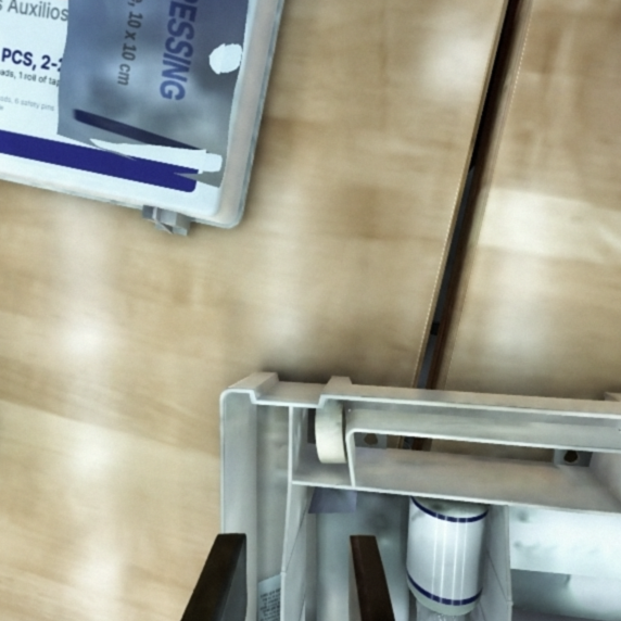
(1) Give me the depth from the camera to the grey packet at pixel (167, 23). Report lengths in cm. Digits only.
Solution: 17.4
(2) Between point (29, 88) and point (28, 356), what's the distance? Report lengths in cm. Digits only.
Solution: 14.2
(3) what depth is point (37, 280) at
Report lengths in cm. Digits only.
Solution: 23.3
